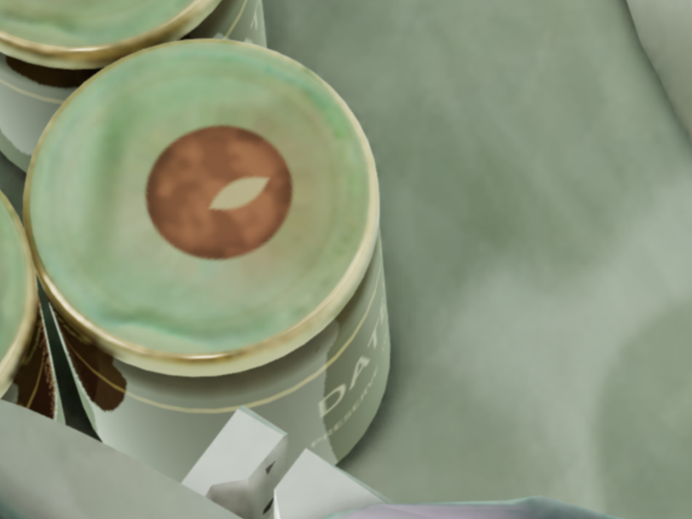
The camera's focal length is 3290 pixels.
point [230, 188] distance from viewpoint = 44.8 centimetres
point [284, 450] / point [270, 166] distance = 14.8 centimetres
distance from camera to point [270, 166] = 44.9 centimetres
point [238, 518] distance from viewpoint = 25.3 centimetres
